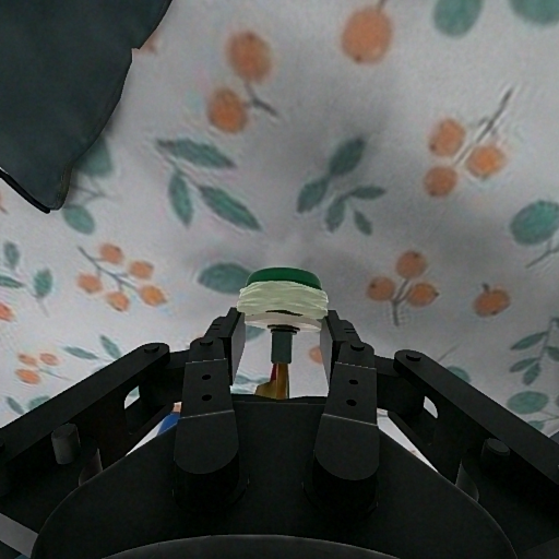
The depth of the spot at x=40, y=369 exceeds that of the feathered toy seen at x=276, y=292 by 6 inches.
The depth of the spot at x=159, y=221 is 8 inches.
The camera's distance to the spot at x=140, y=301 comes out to 9 inches.
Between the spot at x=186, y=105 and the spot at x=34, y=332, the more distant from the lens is the spot at x=34, y=332.
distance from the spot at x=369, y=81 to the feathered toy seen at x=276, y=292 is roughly 5 inches
